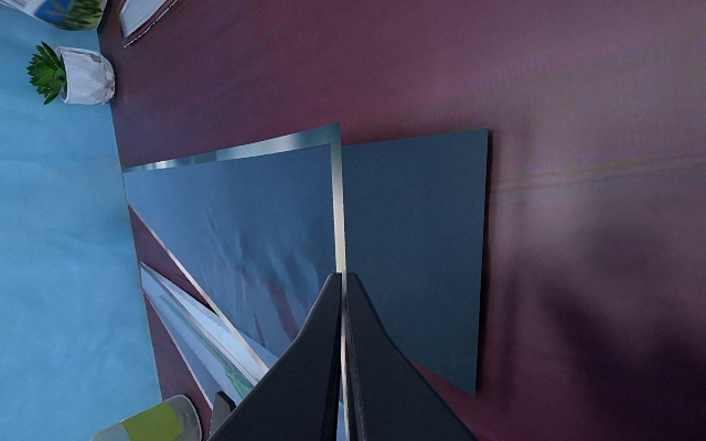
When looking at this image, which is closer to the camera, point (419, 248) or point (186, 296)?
point (419, 248)

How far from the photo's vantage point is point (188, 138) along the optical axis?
34.2cm

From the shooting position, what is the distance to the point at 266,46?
0.246 m

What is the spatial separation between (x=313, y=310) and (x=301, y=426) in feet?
0.109

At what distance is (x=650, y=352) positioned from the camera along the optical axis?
0.130 m

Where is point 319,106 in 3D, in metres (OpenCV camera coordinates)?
(-0.019, -0.064, 0.221)

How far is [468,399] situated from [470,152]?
0.113 m

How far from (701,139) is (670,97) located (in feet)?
0.049

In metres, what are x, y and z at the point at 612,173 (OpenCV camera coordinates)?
(0.085, -0.015, 0.129)

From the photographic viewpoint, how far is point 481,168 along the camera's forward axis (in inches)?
6.00

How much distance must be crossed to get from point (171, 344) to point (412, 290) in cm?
37.2

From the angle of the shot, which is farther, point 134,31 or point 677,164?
point 134,31

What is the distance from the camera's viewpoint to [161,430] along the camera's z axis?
15.71 inches

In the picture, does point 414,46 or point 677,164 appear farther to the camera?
point 414,46

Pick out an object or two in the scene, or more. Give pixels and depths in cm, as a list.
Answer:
- small succulent pot [85, 68]: 41.8 cm

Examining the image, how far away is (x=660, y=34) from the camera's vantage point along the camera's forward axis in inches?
4.56

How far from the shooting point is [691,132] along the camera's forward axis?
4.50 inches

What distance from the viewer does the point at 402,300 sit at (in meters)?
0.197
